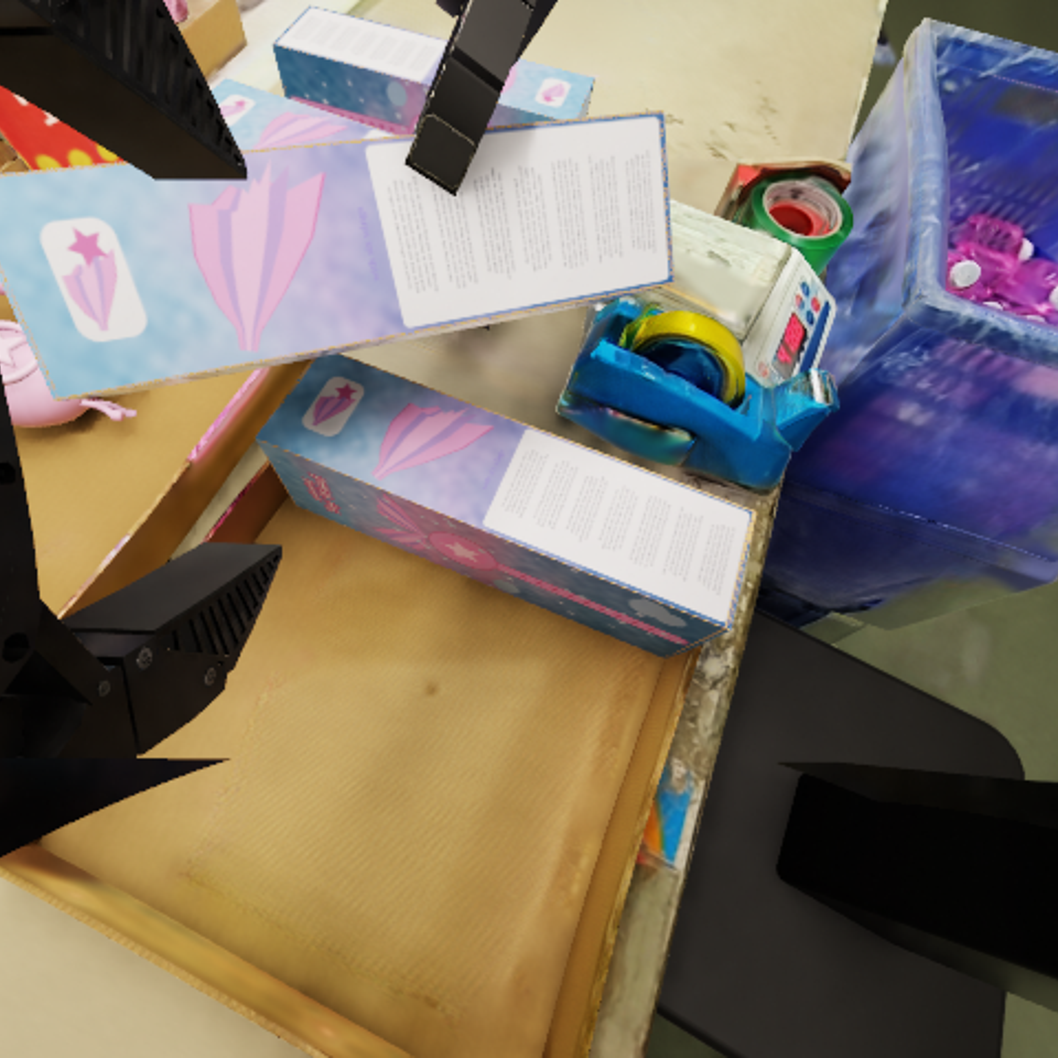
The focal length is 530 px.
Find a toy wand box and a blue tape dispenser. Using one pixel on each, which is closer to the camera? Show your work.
Toy wand box: at (73, 239), depth ≈ 21.9 cm
Blue tape dispenser: at (622, 391), depth ≈ 42.3 cm
Compare the depths: 21.9 < 42.3
Answer: toy wand box
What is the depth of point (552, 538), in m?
0.328
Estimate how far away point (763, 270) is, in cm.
47.7
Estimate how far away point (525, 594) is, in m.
0.400
